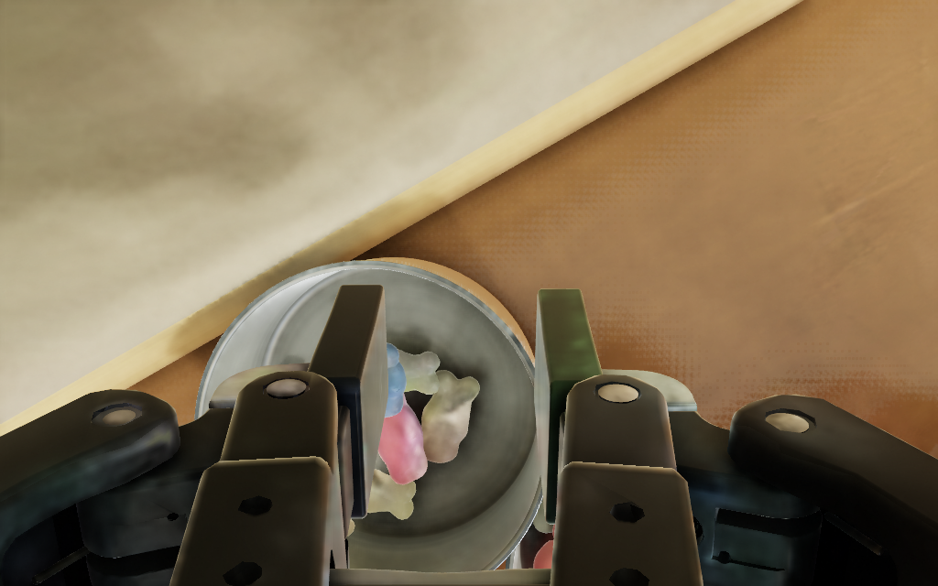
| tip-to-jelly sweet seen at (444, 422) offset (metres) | left: 0.005; down: 0.057; forward: 0.071 |
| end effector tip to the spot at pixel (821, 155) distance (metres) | 0.144 |
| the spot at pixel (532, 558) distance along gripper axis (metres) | 0.067 |
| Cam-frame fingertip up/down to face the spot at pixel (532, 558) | down |
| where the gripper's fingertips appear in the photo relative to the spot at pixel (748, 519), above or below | above |
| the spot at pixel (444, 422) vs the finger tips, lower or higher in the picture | lower |
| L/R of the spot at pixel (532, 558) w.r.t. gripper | right |
